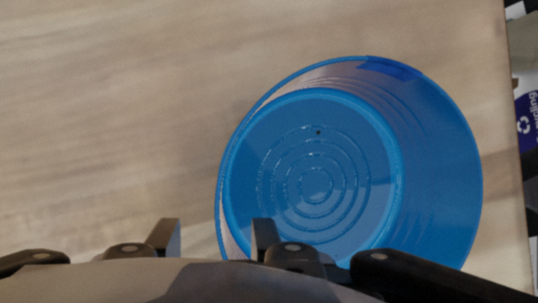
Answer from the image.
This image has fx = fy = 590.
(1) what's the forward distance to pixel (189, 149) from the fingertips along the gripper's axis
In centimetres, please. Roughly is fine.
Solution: Looking down the gripper's axis, the fingertips are behind pixel (189, 149) by 10 cm.
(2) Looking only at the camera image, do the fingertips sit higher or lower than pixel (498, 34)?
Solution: The fingertips are lower in the camera image.
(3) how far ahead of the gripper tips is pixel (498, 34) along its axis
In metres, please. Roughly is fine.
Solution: Looking down the gripper's axis, the fingertips are behind pixel (498, 34) by 0.14 m.
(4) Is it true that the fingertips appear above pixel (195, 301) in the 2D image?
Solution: Yes.
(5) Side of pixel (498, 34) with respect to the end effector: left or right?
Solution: Relative to the end effector, pixel (498, 34) falls on the right.
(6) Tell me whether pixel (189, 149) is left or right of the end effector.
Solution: To bring the tool in line with pixel (189, 149), nudge it left.
